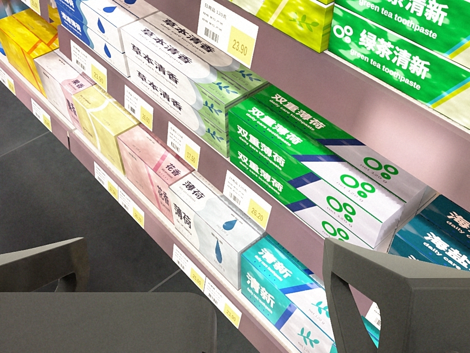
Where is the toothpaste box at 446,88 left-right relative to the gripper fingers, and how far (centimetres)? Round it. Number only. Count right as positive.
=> 16
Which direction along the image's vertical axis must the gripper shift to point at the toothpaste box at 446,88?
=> up
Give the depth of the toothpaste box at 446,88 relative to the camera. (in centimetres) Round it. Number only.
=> 36
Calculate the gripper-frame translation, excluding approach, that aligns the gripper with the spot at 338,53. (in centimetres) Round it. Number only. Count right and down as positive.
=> 10, -4
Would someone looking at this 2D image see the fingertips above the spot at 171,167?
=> No
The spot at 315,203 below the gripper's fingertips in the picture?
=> No
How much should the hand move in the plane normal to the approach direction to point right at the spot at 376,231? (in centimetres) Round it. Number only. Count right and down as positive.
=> 15, 14
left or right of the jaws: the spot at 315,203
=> right
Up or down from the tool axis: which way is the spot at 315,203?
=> down
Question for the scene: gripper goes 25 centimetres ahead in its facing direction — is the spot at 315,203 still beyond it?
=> Yes
